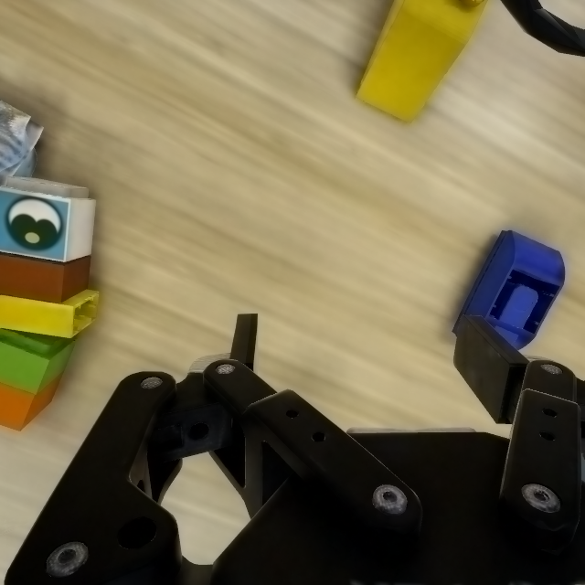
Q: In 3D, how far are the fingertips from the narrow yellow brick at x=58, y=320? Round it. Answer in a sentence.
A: The gap is 5 inches.
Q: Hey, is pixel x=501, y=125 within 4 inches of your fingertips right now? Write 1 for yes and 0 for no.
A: 0
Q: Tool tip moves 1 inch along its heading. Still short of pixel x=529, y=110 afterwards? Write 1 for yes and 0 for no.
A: 1
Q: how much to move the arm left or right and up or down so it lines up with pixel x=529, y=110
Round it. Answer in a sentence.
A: Correction is 4 inches right and 3 inches up.
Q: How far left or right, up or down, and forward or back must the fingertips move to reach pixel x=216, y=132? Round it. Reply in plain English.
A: To get to pixel x=216, y=132: 2 inches left, 3 inches up and 3 inches forward.
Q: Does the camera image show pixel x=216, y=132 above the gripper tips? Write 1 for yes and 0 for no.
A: 1.
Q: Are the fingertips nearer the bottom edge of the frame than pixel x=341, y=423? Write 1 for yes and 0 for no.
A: 0.
